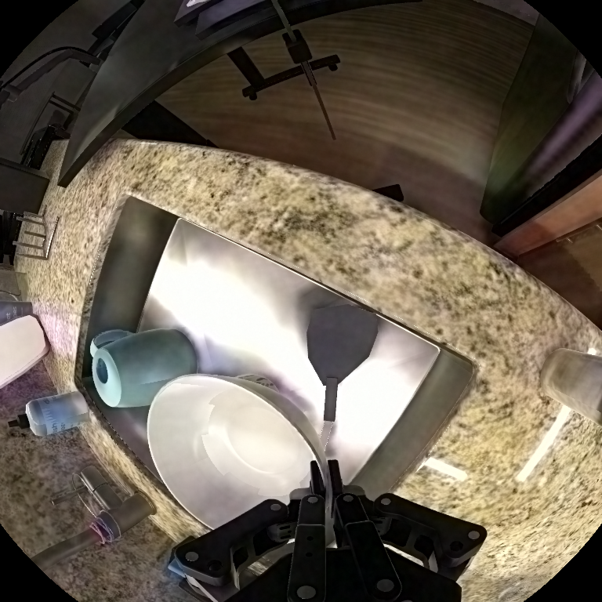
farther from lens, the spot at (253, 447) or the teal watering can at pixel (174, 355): teal watering can at pixel (174, 355)
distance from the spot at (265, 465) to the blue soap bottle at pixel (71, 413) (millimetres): 402
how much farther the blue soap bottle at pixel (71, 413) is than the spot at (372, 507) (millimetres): 207
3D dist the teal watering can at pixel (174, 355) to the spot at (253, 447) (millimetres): 255
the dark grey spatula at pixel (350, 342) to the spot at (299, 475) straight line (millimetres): 204
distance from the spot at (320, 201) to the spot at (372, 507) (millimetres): 228
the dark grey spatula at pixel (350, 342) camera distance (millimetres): 347
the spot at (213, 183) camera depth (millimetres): 256
